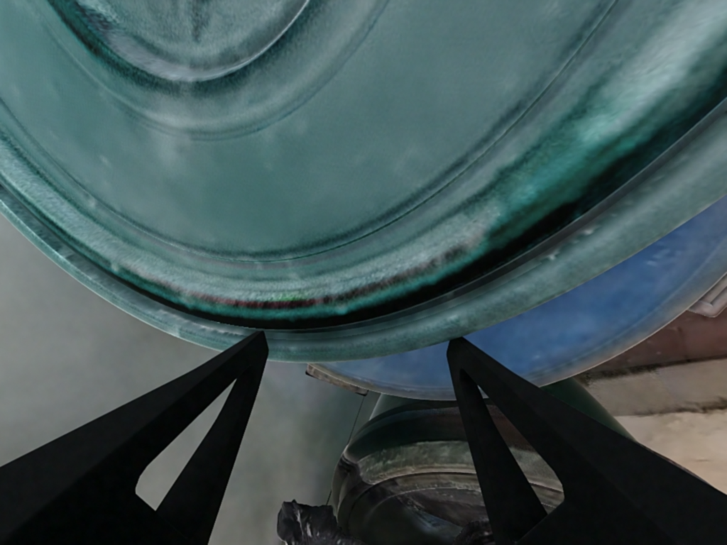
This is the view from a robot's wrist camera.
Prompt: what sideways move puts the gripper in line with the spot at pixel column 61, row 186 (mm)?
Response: 185 millimeters left

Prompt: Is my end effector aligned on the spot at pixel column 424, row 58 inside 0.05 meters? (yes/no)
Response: no

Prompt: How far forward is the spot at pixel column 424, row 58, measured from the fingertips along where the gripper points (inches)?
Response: 1.0 inches

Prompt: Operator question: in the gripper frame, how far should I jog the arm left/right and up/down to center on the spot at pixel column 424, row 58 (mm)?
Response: 23 millimeters right / 107 millimeters up

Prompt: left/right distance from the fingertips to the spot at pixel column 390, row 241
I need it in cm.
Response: 1.4 centimeters right

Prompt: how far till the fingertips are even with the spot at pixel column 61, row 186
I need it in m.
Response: 0.070 meters

